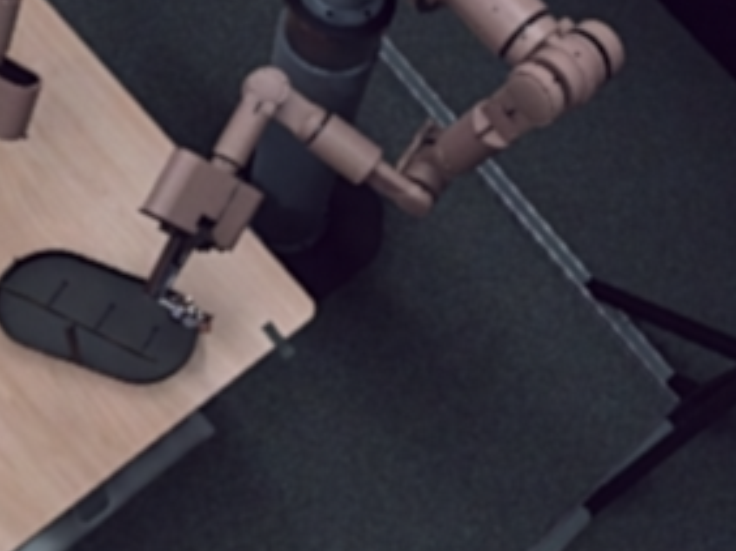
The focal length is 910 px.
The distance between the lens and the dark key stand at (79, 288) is 1.51 m.
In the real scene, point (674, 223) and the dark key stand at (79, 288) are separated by 1.68 m, point to point.
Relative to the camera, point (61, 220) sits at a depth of 1.55 m.
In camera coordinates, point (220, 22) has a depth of 2.49 m.
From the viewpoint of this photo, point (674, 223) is 2.53 m away.
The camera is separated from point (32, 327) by 1.48 m.
